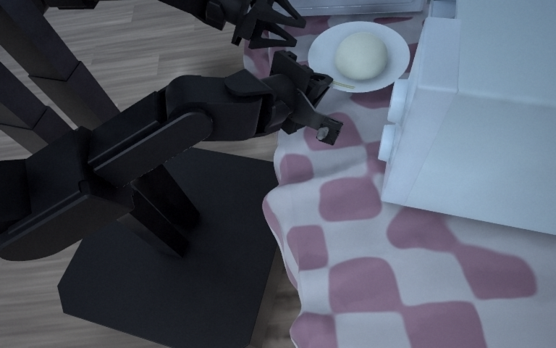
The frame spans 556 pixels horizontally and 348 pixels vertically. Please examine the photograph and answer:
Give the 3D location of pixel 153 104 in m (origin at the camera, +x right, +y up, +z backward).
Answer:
(-0.146, 0.082, -0.424)

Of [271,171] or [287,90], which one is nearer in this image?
[287,90]

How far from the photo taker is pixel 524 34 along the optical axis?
0.33 m

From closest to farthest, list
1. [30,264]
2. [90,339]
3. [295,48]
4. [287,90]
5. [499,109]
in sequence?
[499,109] < [287,90] < [295,48] < [90,339] < [30,264]

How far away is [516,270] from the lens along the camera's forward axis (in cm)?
47.5

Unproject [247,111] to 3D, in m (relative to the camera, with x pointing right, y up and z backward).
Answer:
(-0.036, 0.074, -0.428)

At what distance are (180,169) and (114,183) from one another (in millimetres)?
795

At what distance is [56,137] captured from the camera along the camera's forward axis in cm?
56.2

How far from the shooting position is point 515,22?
343 mm

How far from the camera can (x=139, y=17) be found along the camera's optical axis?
205.8 centimetres

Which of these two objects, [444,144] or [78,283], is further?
[78,283]

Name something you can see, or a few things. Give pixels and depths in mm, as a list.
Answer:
- steamed bun (371,60): 540 mm

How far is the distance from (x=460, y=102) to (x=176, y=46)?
6.028 feet

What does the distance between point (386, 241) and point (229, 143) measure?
3.731 ft

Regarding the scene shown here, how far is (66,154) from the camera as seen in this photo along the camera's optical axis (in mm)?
424

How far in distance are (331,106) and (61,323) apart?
1.24 metres

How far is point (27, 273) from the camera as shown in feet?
4.49

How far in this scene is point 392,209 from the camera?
534 millimetres
